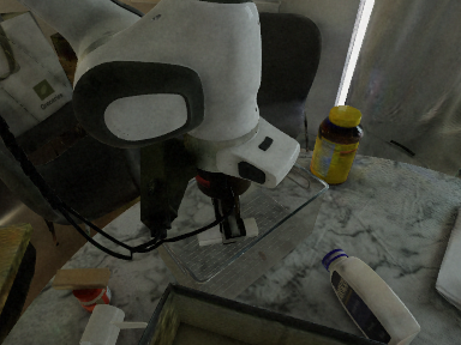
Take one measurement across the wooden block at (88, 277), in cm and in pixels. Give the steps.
Real span ≈ 7.8 cm
Endpoints: (54, 279), (109, 277)
Span in pixels = √((109 - 54)² + (279 - 277)²) = 55 px
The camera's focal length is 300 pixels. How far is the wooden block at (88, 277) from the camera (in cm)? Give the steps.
Distance = focal length × real span / span in pixels = 300 × 7.8 / 55 = 42.5 cm
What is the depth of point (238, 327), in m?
0.393
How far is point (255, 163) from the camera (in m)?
0.300
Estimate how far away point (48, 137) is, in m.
1.333
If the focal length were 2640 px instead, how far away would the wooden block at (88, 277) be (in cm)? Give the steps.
Distance = focal length × real span / span in pixels = 2640 × 7.8 / 55 = 374.4 cm
